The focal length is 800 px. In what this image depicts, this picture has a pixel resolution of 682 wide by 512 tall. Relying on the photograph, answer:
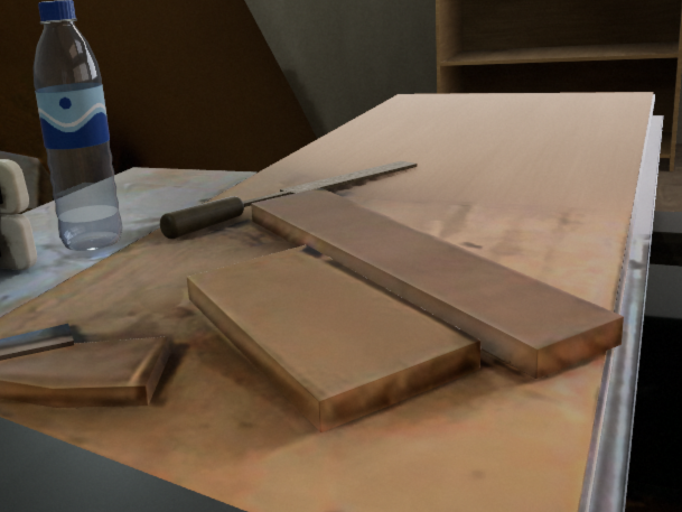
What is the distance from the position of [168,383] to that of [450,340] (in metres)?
0.172

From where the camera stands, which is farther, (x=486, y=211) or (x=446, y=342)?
(x=486, y=211)

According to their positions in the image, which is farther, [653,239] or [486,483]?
[653,239]

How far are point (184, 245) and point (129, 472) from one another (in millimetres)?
400

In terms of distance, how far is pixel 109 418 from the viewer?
44.8 centimetres

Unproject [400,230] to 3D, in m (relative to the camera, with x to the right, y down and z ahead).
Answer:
(0.049, -0.022, 0.687)

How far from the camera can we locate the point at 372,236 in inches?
26.50

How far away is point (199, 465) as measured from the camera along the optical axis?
40.3cm

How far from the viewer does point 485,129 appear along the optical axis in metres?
1.168

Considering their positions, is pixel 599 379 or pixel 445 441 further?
pixel 599 379

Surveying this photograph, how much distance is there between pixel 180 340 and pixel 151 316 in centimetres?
5.2

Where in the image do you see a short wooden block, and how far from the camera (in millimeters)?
(343,331), 502 millimeters

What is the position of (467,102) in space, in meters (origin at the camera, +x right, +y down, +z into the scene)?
(0.213, -0.260, 1.393)

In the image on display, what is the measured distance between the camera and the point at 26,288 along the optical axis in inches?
25.53

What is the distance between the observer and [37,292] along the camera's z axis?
63.8cm

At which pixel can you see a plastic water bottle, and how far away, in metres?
(74, 122), 0.684 metres

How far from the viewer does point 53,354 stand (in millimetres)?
498

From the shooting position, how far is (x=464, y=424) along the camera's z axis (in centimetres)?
43.3

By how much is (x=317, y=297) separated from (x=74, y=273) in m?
0.246
